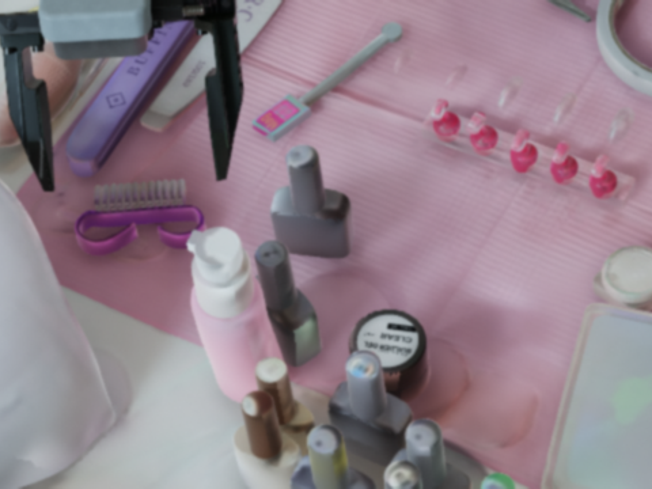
From the viewpoint of this photo, the purple nail buffer near (122, 101) is 46.9 inches away.
From the lens, the grey magnet stick near (287, 110) is about 46.7 inches away.
A string stretched from the clear nail stand near (443, 129) to the purple nail buffer near (122, 101) would measure 6.6 inches.
